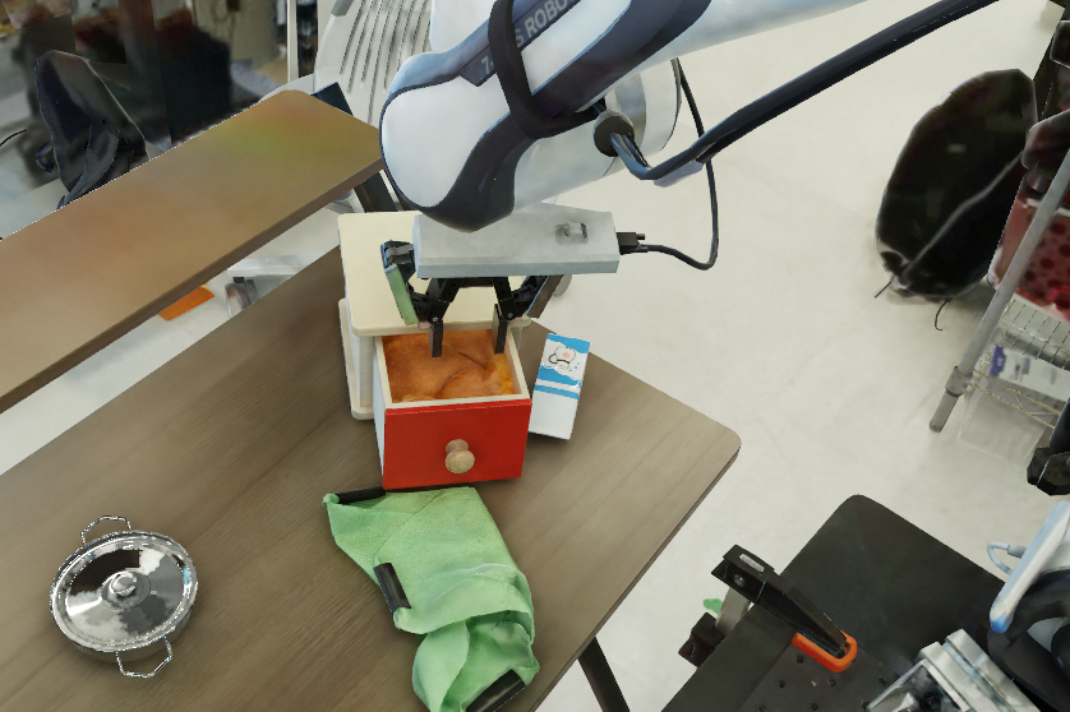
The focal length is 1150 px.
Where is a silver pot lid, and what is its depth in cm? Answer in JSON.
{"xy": [135, 600], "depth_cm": 80.9}
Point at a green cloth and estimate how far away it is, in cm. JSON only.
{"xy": [464, 567], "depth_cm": 86.9}
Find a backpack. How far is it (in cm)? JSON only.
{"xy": [81, 126], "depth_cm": 216.4}
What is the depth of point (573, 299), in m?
2.222
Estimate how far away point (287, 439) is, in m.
0.973
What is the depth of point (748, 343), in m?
2.181
